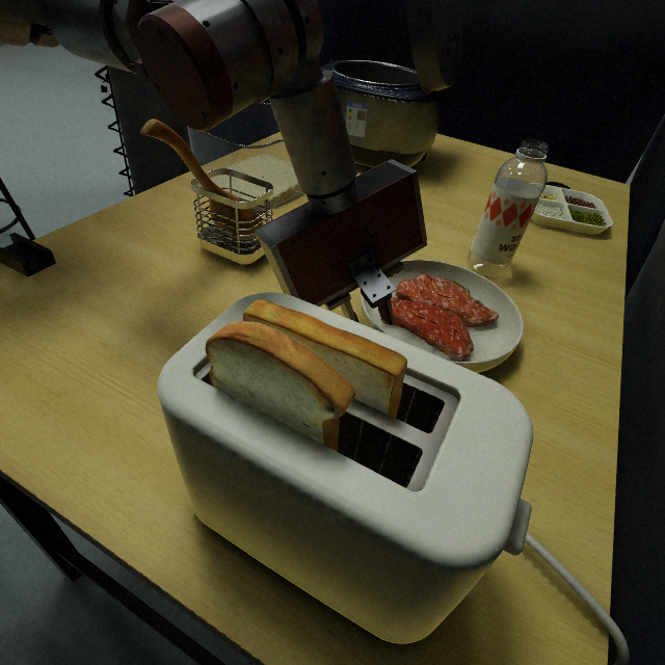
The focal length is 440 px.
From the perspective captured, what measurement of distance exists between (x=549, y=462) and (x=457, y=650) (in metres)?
0.205

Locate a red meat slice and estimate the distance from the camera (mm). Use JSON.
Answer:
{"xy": [444, 335], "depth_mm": 539}

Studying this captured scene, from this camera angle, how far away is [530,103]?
1357 mm

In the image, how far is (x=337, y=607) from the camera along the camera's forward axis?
0.307 meters

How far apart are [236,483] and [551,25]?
151.8 cm

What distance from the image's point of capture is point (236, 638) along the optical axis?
30.6cm

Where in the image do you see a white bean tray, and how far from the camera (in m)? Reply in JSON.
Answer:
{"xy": [562, 194], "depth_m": 0.894}

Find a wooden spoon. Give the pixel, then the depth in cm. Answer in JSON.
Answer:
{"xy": [188, 156], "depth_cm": 52.4}

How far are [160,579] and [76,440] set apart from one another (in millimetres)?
159

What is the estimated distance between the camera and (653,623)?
0.368m

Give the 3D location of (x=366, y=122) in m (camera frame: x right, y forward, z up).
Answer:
(0.067, 0.859, 0.415)

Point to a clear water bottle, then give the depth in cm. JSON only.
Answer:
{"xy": [490, 235], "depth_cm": 63.8}

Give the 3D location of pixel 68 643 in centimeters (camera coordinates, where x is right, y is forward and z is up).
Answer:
(-53.4, 87.9, -62.8)

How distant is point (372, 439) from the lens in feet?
0.915

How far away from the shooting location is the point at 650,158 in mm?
1201

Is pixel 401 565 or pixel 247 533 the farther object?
pixel 247 533

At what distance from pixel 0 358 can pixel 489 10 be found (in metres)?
1.506

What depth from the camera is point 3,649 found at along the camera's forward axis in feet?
2.826

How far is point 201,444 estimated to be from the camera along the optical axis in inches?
9.98

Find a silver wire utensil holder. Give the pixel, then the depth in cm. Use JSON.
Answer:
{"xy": [228, 250], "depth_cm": 62.3}

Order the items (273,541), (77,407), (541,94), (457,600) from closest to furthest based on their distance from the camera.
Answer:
(457,600) → (273,541) → (77,407) → (541,94)

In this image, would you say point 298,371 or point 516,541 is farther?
point 516,541
